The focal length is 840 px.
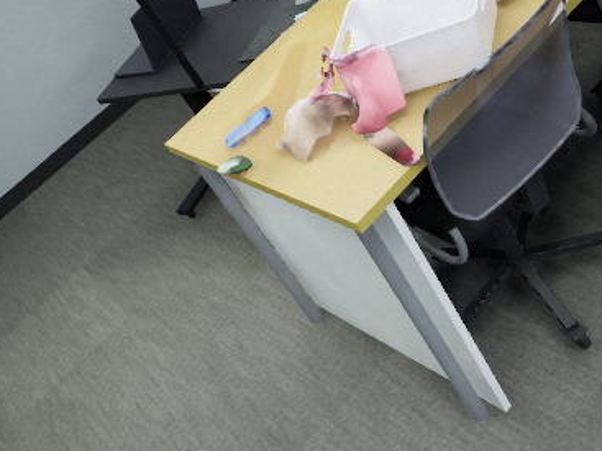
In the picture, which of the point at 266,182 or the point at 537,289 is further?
the point at 537,289

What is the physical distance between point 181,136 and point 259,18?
35.93 inches

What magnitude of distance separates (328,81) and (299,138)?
0.157 meters

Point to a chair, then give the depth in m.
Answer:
(529, 84), 1.913 m

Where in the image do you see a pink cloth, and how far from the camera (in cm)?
(363, 72), 199.8 cm

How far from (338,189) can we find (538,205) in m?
0.568

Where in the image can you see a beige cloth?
(307,118)

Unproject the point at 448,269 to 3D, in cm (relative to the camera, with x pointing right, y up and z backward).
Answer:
(49.1, -14.7, -280.9)

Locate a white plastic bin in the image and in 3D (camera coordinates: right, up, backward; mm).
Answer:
(442, 4), at (360, 566, -2154)

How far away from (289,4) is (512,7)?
48.96 inches

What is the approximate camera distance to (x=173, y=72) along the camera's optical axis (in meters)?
3.247

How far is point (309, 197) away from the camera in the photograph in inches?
77.20

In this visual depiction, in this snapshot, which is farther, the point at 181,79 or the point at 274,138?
the point at 181,79

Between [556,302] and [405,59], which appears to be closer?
[405,59]

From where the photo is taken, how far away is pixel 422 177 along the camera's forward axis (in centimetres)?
237.4

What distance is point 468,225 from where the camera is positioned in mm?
2149

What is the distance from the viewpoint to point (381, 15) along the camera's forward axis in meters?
2.217

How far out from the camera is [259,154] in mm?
2203

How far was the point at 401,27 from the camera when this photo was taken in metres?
2.227

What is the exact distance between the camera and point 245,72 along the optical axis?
2.589m

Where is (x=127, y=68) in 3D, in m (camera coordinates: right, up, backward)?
(-0.712, 0.645, -3.440)
